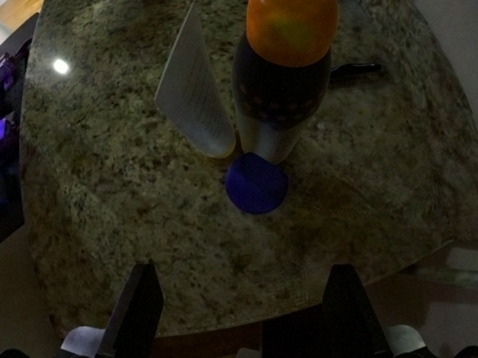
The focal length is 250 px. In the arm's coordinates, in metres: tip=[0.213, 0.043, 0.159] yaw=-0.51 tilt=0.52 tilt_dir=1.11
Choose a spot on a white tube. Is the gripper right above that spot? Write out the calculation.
White tube: at (185, 64)
Going straight down, the gripper lands at: (244, 233)
Offset right in the image ≈ -0.028 m
Offset up in the image ≈ 0.092 m
Image right, in the arm's axes = (cos(yaw), sin(yaw)) = (cos(-0.51), sin(-0.51)) = (0.873, -0.488)
Image up, in the arm's axes = (-sin(yaw), cos(yaw)) = (0.488, 0.873)
Move = offset right × image right + offset up × image up = -0.028 × (0.873, -0.488) + 0.092 × (0.488, 0.873) = (0.020, 0.094) m
New position = tip + move = (0.213, 0.043) + (0.020, 0.094) = (0.233, 0.137) m
Distance to move = √(0.020² + 0.094²) = 0.096 m
Lined up (within 0.02 m)? 0.096 ≥ 0.02, so no
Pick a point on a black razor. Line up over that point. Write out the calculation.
Black razor: at (345, 69)
Going straight down, the gripper lands at: (244, 233)
Offset right in the image ≈ 0.119 m
Offset up in the image ≈ 0.182 m
Image right, in the arm's axes = (cos(yaw), sin(yaw)) = (cos(-0.51), sin(-0.51)) = (0.873, -0.488)
Image up, in the arm's axes = (-sin(yaw), cos(yaw)) = (0.488, 0.873)
Move = offset right × image right + offset up × image up = 0.119 × (0.873, -0.488) + 0.182 × (0.488, 0.873) = (0.193, 0.101) m
New position = tip + move = (0.213, 0.043) + (0.193, 0.101) = (0.406, 0.144) m
Distance to move = √(0.193² + 0.101²) = 0.218 m
Lined up before the move (within 0.02 m)? 0.218 ≥ 0.02, so no
